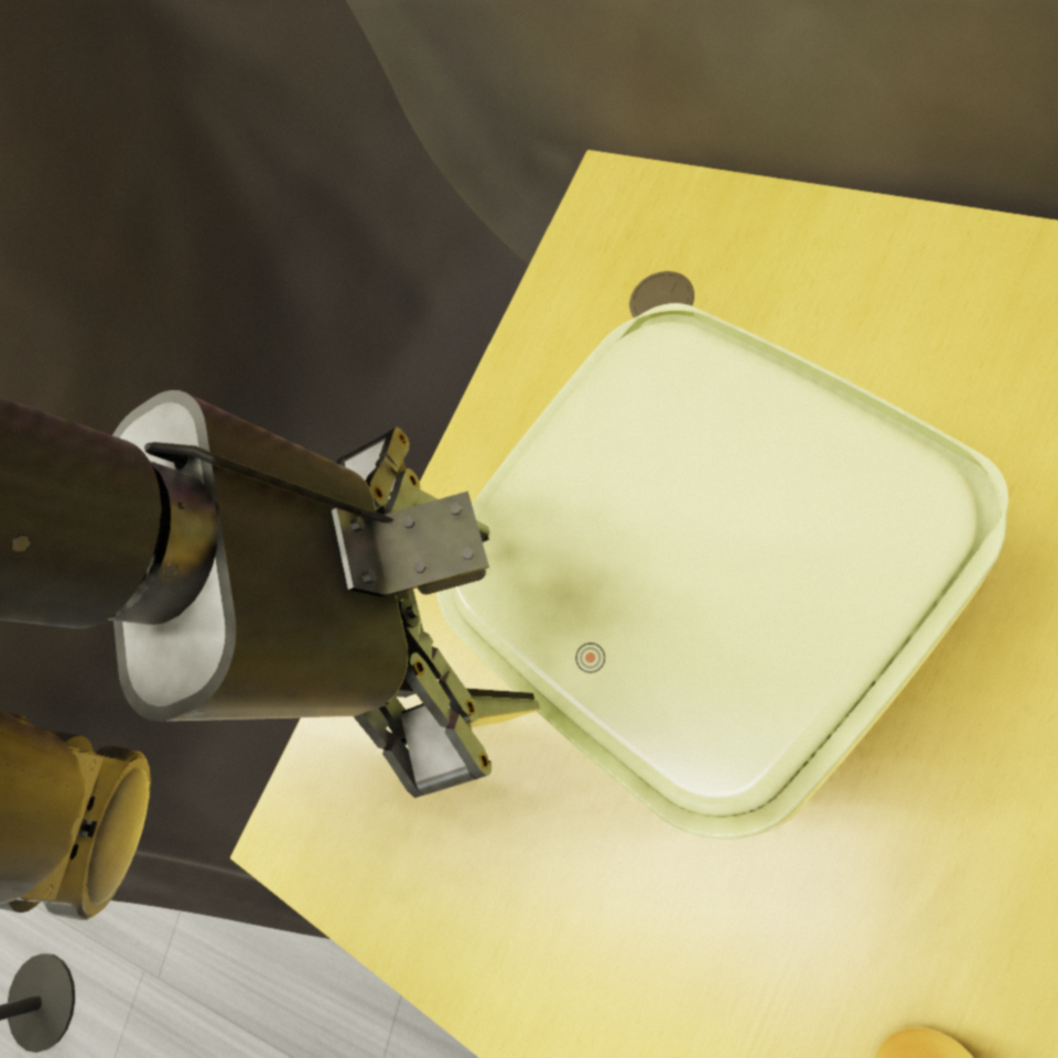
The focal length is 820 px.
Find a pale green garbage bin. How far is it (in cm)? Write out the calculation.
Position in the image: (709, 456)
Edge pixels: (570, 741), (855, 384)
Apparent size = sqrt((855 - 570)^2 + (741 - 384)^2) = 457 px
Physical size: about 22.0 cm
Depth = focal length * physical size / apparent size = 820 * 22.0 / 457 = 39.5 cm
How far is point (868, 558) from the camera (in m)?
0.353
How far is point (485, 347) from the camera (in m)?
1.190
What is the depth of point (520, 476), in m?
0.431
